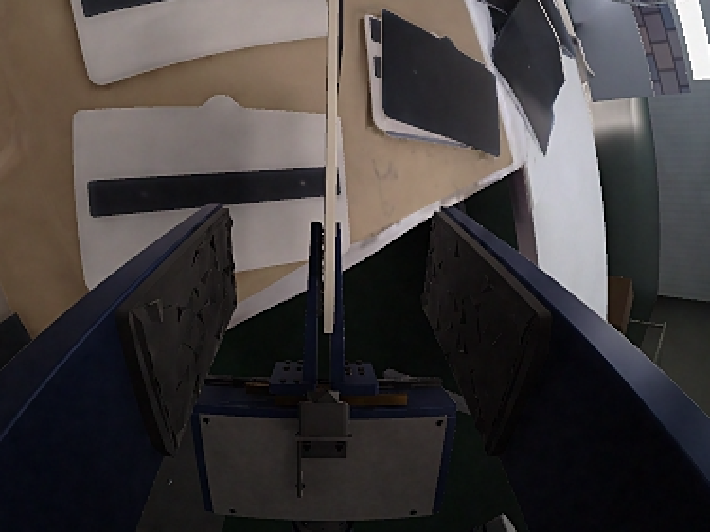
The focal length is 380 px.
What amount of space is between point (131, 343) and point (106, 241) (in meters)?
0.295

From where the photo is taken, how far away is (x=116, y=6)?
23.6cm

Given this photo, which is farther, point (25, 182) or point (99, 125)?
point (99, 125)

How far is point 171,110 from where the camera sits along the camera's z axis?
0.293m

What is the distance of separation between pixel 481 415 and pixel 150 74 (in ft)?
1.183

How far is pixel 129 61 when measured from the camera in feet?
0.851

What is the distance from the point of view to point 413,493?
20.5 centimetres

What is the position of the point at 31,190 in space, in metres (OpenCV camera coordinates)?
(-0.262, -0.064, 0.224)

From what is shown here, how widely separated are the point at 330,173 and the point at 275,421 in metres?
0.167

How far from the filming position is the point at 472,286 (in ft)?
0.201

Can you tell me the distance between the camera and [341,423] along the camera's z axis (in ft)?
0.549

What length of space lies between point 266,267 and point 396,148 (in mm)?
232

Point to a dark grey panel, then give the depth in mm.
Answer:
(434,82), 489 mm

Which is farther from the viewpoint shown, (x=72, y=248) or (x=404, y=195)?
(x=404, y=195)

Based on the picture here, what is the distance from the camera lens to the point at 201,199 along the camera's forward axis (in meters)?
0.319

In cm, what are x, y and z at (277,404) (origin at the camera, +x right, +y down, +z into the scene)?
(-4.3, 7.7, 19.8)

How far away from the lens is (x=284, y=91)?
365 millimetres
